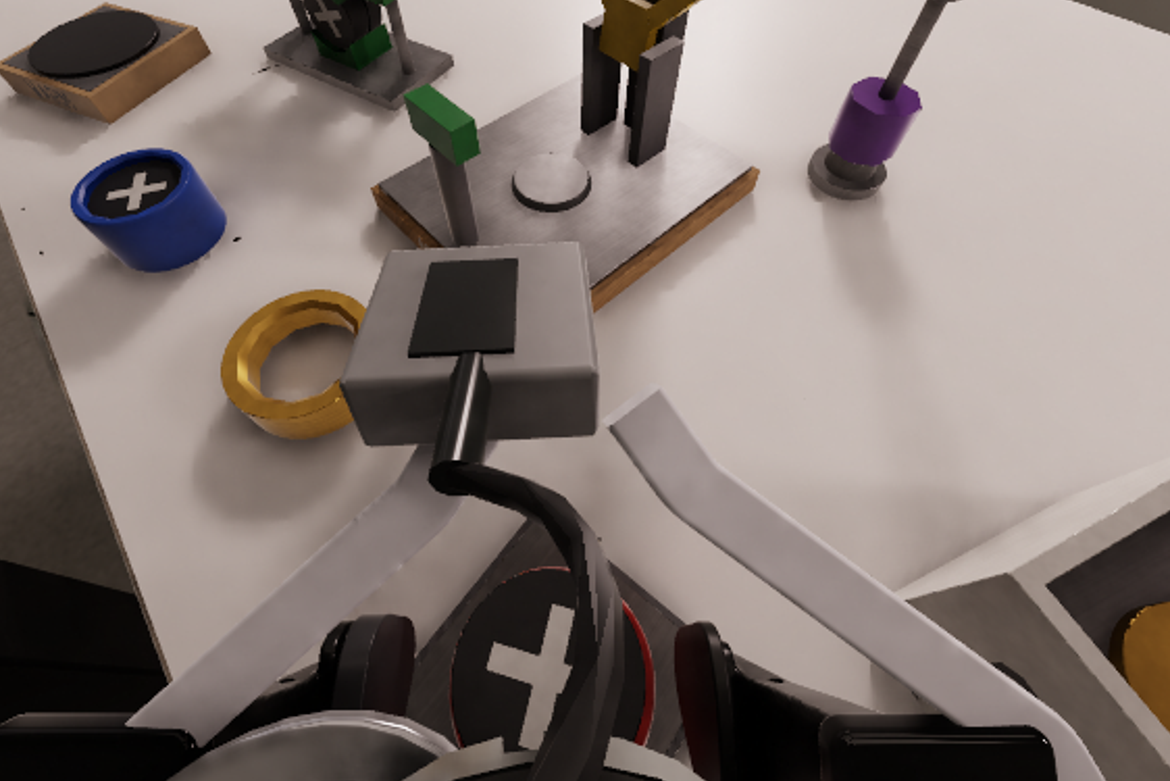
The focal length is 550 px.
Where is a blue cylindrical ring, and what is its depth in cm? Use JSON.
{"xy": [180, 211], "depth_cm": 29.8}
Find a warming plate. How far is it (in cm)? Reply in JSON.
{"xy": [119, 69], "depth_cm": 39.3}
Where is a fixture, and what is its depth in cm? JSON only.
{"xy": [550, 161], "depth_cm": 32.8}
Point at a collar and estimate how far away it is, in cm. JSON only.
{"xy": [309, 419], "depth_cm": 24.3}
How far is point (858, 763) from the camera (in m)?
0.073
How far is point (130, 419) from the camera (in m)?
0.264
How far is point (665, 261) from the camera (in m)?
0.316
